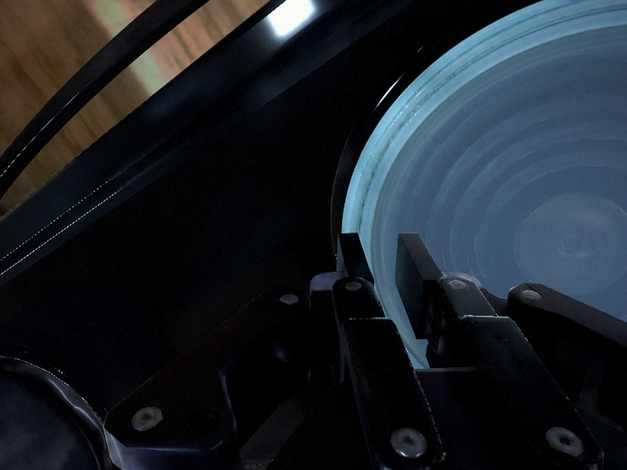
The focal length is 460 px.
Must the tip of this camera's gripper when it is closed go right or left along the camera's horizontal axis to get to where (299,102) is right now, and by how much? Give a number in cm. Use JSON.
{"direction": "left", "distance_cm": 3.1}

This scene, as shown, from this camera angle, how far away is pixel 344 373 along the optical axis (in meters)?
0.104

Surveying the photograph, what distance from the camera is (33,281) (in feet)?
1.091

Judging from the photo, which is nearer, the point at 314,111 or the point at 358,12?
the point at 358,12

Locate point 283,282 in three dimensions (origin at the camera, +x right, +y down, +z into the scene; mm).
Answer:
(-18, 29, 276)

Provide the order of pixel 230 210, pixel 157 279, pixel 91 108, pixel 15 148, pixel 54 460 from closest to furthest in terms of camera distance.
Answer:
pixel 230 210, pixel 157 279, pixel 54 460, pixel 15 148, pixel 91 108

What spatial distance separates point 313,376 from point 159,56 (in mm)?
1153

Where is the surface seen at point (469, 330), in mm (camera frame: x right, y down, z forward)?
(35, 21, 102)

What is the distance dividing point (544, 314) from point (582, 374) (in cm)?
2.0

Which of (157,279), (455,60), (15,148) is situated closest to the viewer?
(455,60)

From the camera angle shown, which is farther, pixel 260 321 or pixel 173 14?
pixel 173 14

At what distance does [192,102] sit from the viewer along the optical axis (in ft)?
0.776

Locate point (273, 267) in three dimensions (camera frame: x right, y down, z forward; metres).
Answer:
(-0.024, 0.019, 0.274)

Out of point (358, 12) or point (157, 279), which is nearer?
point (358, 12)

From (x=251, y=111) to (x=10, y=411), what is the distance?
0.274 meters

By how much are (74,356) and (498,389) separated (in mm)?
349

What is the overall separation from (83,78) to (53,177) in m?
0.099

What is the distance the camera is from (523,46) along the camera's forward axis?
178 mm

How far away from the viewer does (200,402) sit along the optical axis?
0.283 ft

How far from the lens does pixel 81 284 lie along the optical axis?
0.321 metres

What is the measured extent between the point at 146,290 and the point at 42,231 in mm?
77

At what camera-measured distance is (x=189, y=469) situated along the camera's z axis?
0.079 m

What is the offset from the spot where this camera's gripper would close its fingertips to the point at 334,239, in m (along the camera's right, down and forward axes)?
(-0.012, -0.006, 0.079)

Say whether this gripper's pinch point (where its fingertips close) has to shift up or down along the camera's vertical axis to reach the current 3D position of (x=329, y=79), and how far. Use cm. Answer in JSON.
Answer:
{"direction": "up", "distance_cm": 8.5}

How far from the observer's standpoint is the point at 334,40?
0.217m

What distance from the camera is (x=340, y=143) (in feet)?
0.772

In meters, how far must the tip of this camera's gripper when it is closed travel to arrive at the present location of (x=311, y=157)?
0.088
